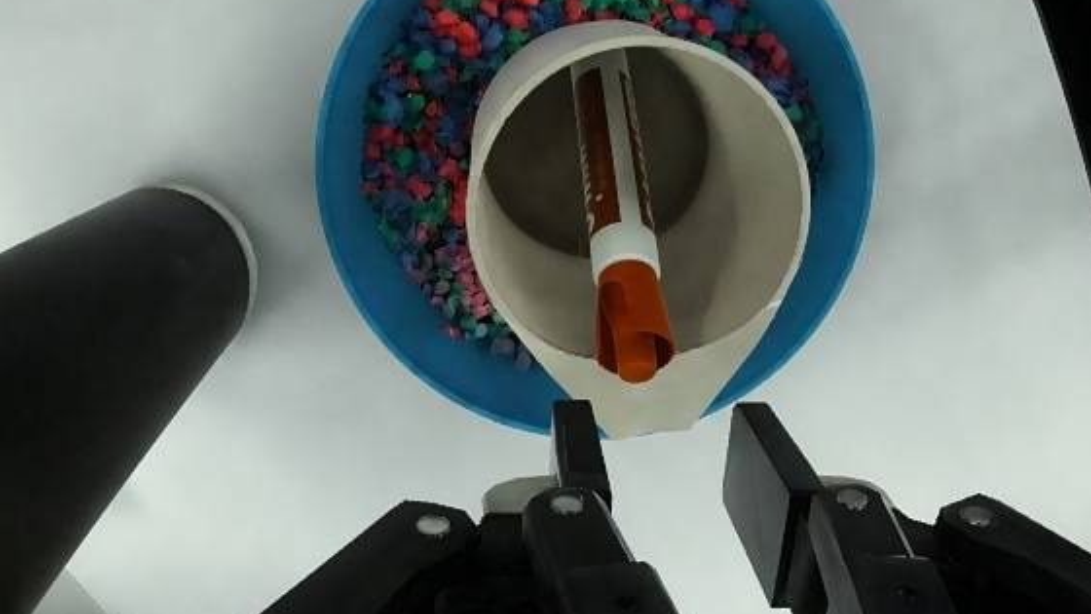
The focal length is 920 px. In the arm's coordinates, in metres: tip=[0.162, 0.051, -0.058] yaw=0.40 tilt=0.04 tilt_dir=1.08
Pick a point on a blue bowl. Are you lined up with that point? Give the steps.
Blue bowl: pixel (410, 318)
Where the gripper would land: (625, 378)
Gap right in the picture ~ -0.056 m
Gap up in the picture ~ -0.013 m, ignoring height (the point only appears above the landing spot because of the viewpoint)
Picture right, in the arm's axes = (cos(yaw), sin(yaw)) = (cos(0.40), sin(0.40)) = (0.921, 0.389)
Picture up, in the arm's axes = (-sin(yaw), cos(yaw)) = (-0.389, 0.921)
Move = gap right * picture right + gap up * picture up = -0.056 * (0.921, 0.389) + (-0.013) * (-0.389, 0.921) = (-0.047, -0.034) m
Goal = tip + move = (0.162, 0.051) + (-0.047, -0.034) = (0.115, 0.017) m
Distance to move = sqrt((-0.047)**2 + (-0.034)**2) = 0.058 m
Lined up (within 0.02 m)? 0.058 >= 0.02, so no
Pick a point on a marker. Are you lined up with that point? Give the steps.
Marker: pixel (614, 153)
Where the gripper would land: (625, 378)
Gap right in the picture ~ 0.002 m
Gap up in the picture ~ 0.046 m
Picture right, in the arm's axes = (cos(yaw), sin(yaw)) = (cos(0.40), sin(0.40)) = (0.921, 0.389)
Picture up, in the arm's axes = (-sin(yaw), cos(yaw)) = (-0.389, 0.921)
Move = gap right * picture right + gap up * picture up = 0.002 * (0.921, 0.389) + 0.046 * (-0.389, 0.921) = (-0.016, 0.043) m
Goal = tip + move = (0.162, 0.051) + (-0.016, 0.043) = (0.146, 0.094) m
Distance to move = sqrt((-0.016)**2 + 0.043**2) = 0.046 m
Lined up (within 0.02 m)? 0.046 >= 0.02, so no
